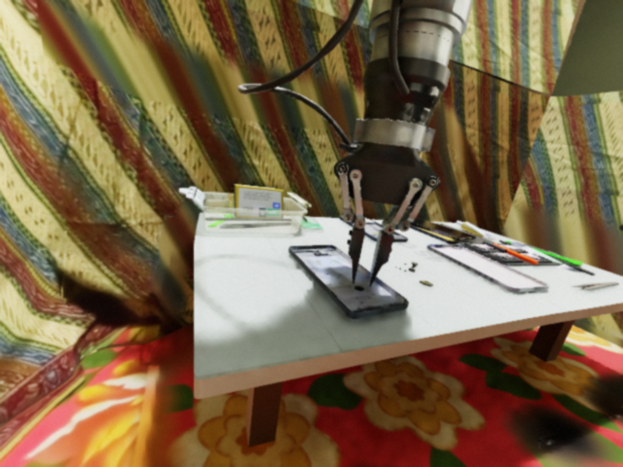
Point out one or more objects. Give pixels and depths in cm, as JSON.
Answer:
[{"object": "pink phone back cover", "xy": [529, 283], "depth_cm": 37.0}, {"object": "black screwdriver bit case", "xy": [500, 258], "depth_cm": 44.9}, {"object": "clear plastic tool box", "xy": [259, 222], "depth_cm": 41.1}]

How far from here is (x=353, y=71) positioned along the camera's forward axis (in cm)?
51.3

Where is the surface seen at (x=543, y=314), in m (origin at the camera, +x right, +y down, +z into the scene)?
(0.253, 0.088, 0.294)

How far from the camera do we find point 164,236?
0.468m

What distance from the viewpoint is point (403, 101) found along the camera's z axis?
0.684 feet

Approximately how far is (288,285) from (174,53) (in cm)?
38.9

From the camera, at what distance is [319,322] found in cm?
22.5

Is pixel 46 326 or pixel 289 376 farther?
pixel 46 326

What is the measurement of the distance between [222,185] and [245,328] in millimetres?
344

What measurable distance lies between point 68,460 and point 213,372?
0.255 m

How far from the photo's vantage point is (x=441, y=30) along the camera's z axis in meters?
0.194

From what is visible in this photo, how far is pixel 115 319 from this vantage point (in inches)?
17.16

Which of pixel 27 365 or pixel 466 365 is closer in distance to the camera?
pixel 27 365

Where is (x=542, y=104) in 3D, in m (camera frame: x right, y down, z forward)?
(0.613, -0.342, 0.716)

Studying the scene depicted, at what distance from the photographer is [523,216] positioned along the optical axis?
30.72 inches

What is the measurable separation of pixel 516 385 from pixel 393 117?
486 mm

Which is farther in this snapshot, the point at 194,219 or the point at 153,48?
the point at 194,219

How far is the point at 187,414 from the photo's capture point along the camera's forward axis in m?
0.333
